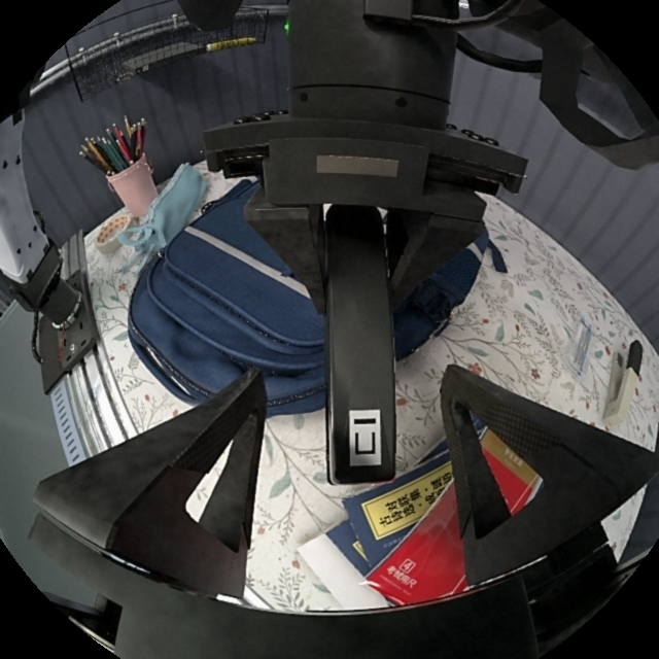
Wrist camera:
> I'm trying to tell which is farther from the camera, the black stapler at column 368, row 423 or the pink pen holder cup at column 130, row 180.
Given the black stapler at column 368, row 423 and the pink pen holder cup at column 130, row 180, the farther one from the lens is the pink pen holder cup.
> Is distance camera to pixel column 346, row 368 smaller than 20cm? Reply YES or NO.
YES
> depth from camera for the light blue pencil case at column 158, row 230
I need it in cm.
The camera is separated from the light blue pencil case at column 158, row 230 by 32.2cm.
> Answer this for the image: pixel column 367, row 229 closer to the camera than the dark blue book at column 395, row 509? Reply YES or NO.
YES
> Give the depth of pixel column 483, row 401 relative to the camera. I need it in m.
Looking through the camera, pixel column 483, row 401 is about 0.067m away.
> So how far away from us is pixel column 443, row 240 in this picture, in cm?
In camera coordinates, pixel column 443, row 240 has a depth of 8.2cm.
